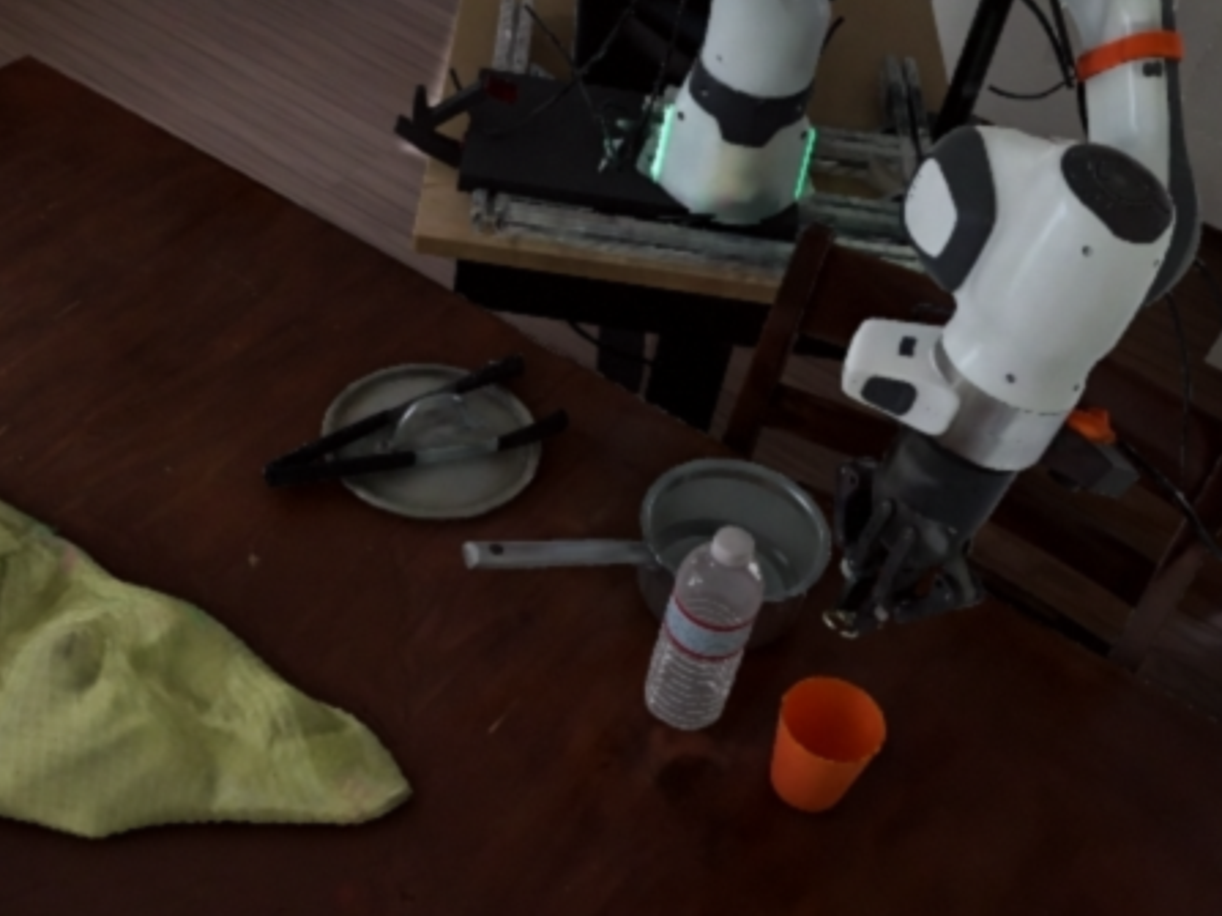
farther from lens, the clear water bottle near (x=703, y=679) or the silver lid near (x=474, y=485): the silver lid
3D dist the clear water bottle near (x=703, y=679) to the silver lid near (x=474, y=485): 30.3 cm
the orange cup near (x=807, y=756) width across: 9.8 cm
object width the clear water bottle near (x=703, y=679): 6.2 cm
